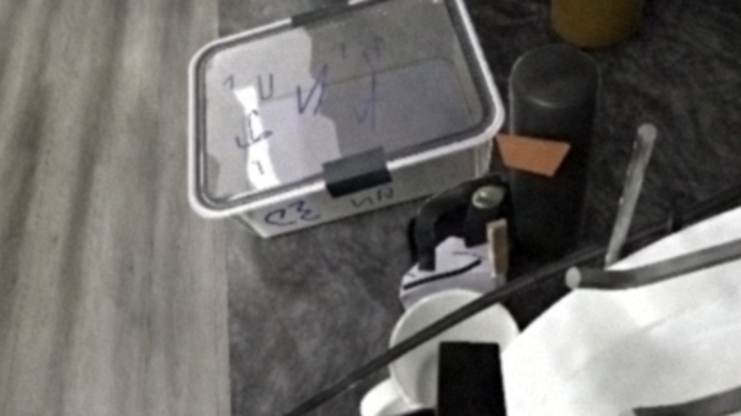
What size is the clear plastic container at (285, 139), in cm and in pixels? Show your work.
Real span ~ 27.0 cm
Edges: (188, 154), (488, 70)
Span in pixels = sqrt((488 - 188)**2 + (154 - 70)**2) = 312 px
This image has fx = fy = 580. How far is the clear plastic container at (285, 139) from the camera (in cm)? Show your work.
Distance = focal length * real span / span in pixels = 580 * 27.0 / 312 = 50.2 cm
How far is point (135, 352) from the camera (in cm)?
148.3
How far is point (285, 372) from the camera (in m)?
0.474
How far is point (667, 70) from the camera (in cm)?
58.6
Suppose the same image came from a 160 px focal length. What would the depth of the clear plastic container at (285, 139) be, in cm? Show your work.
Distance = focal length * real span / span in pixels = 160 * 27.0 / 312 = 13.8 cm
